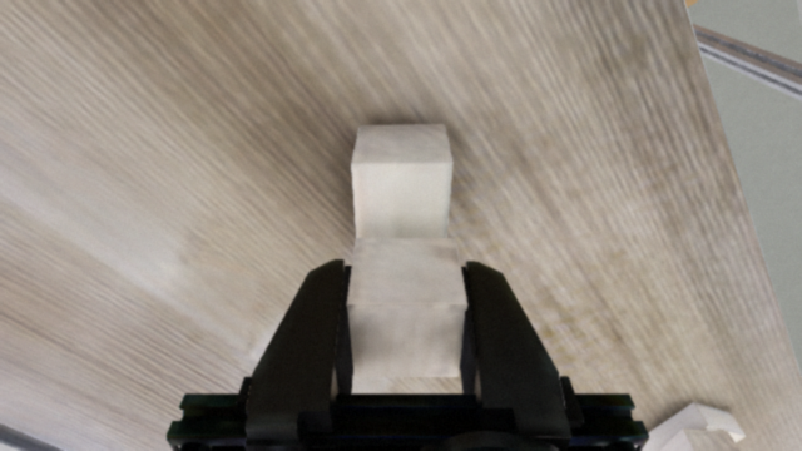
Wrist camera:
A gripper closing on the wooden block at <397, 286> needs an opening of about 30 mm.
